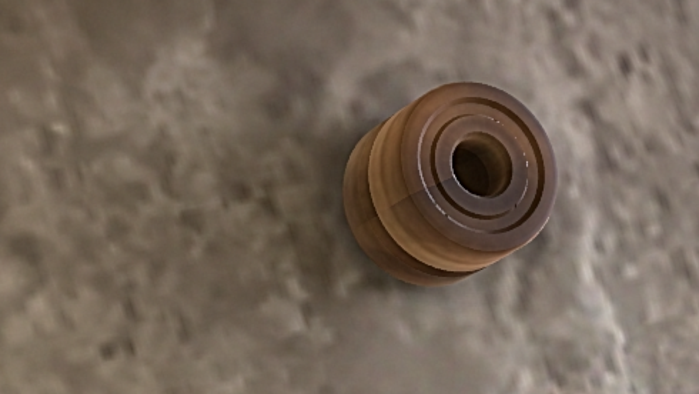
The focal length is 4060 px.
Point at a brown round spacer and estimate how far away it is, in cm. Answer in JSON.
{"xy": [454, 186], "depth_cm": 74.5}
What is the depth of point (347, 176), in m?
0.762
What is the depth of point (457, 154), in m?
0.761
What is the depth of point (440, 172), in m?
0.744
